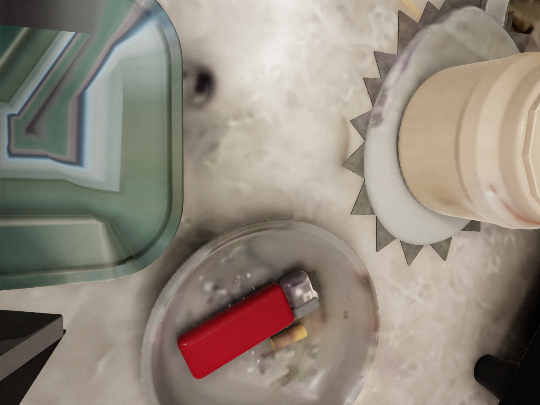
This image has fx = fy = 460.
Input: The red lighter @ (271, 307) to the point at (506, 387), how far? Reply in plain English.
Output: The distance is about 0.176 metres.
Input: Looking at this photo, what's the depth of the red lighter @ (271, 307)? Reply in plain English.
Output: Maybe 0.242 metres.
Input: camera to the point at (14, 368) longer than camera to the point at (145, 229)?
Output: No.
